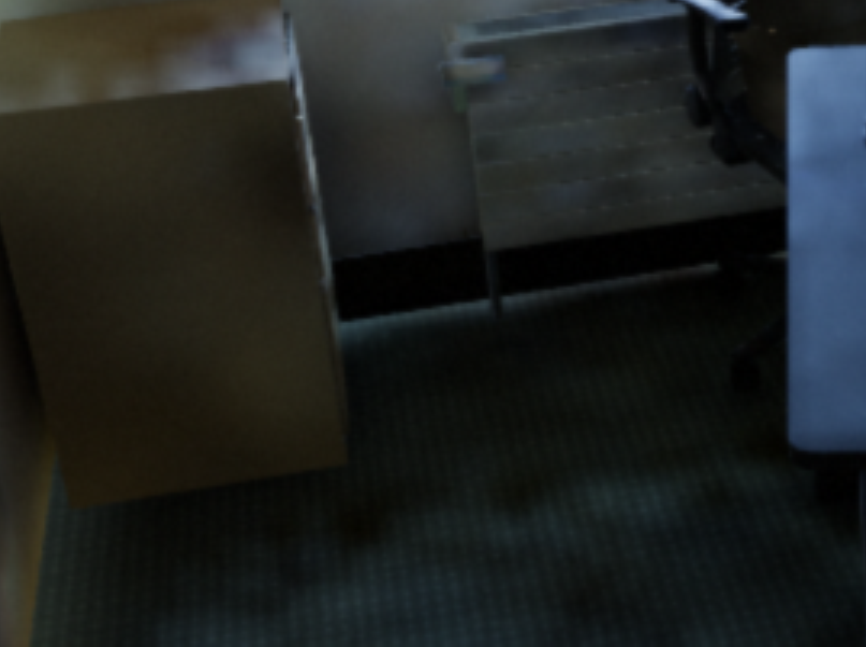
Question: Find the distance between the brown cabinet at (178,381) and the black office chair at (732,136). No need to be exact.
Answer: 3 ft

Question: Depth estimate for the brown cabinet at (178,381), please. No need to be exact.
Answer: 11 ft

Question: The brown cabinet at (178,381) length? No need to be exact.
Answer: 3 ft

